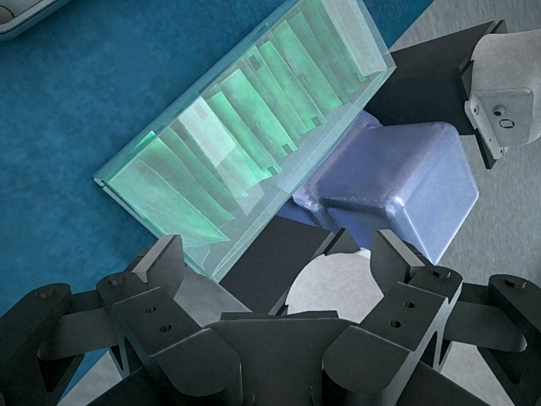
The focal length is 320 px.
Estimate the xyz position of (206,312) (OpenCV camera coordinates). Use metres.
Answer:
(-0.228, 0.391, 1.144)

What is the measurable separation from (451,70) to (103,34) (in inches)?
20.65

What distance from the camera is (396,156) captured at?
0.514m

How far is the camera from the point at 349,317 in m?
0.325

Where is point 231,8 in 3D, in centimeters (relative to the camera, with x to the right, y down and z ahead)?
(-3.7, -18.4, 30.3)

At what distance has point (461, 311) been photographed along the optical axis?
9.5 centimetres

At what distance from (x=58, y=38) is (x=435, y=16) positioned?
1.906 m

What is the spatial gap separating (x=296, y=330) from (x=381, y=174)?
46.3 cm

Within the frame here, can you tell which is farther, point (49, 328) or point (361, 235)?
point (361, 235)

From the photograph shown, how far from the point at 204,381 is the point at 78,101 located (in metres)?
0.261

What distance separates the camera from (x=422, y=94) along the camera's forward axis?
1.984 ft

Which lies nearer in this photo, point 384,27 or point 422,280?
point 422,280

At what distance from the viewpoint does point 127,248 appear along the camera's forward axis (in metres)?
0.280

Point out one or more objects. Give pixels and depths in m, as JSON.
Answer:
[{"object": "clear box", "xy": [201, 184], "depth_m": 0.202}]

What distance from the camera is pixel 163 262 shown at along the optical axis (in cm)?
12.0

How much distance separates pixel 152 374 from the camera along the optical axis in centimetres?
6.2

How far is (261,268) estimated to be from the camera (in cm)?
44.4

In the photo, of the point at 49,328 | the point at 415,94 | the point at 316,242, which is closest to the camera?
the point at 49,328
